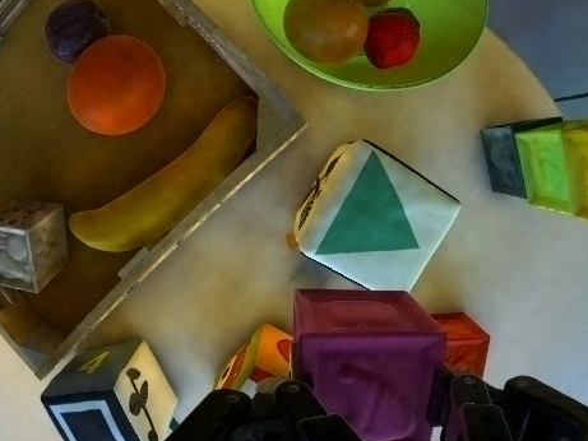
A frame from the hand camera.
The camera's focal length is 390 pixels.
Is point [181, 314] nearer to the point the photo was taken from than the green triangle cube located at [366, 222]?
No
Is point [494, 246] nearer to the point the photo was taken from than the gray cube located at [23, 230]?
No
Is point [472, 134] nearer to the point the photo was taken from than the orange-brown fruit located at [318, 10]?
No
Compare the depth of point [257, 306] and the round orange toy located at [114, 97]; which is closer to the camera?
Going with the round orange toy located at [114, 97].
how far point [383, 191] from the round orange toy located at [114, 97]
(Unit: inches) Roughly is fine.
Estimated: 7 in.
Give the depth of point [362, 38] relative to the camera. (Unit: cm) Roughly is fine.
Somewhere near 24 cm.
